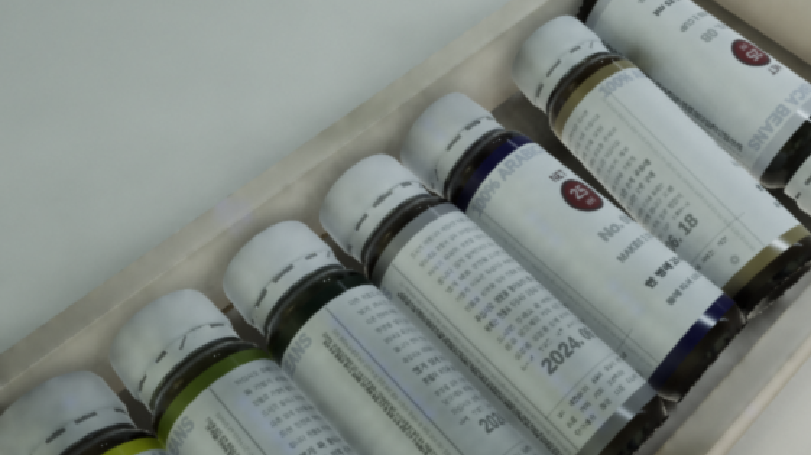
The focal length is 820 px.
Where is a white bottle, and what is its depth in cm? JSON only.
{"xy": [646, 172], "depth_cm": 17.2}
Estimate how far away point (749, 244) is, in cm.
16.1
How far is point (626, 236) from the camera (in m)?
0.161
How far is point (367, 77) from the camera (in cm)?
21.4
